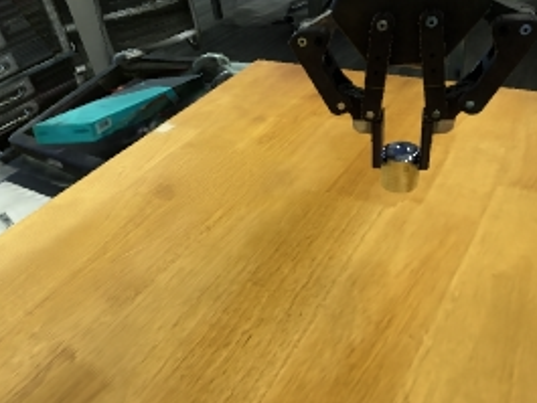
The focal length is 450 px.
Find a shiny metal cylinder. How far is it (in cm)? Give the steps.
Position in the image: (404, 152)
Opposite edges: (400, 141), (400, 192)
Span in pixels = 192 - 141 = 51 px
Physical span ~ 3.6 cm
Distance from the camera = focal length * physical span / span in pixels = 450 * 3.6 / 51 = 31.8 cm
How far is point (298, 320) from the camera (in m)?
0.36
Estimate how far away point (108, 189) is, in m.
0.56
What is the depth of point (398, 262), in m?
0.40
